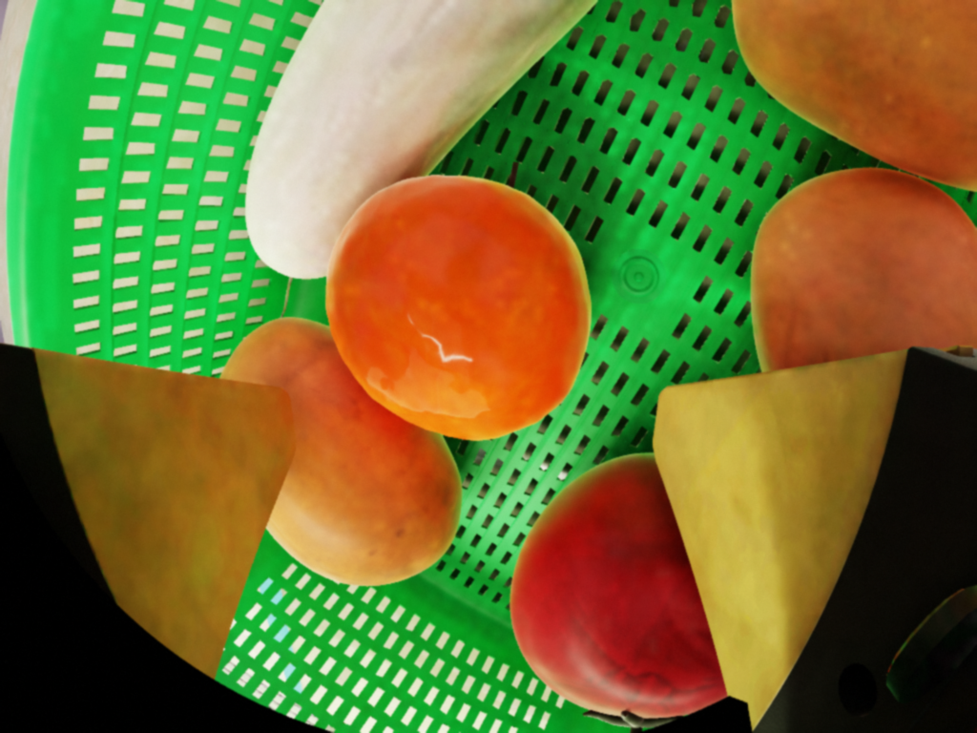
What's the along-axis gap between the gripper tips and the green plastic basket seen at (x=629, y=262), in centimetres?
3.8 cm
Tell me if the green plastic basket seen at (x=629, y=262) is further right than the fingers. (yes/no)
yes
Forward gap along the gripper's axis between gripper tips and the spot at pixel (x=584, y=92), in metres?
0.040 m
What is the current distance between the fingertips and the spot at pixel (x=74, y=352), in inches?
4.3 in
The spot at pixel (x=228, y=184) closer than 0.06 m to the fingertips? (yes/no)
no
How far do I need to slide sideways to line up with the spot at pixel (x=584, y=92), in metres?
right 0.028 m
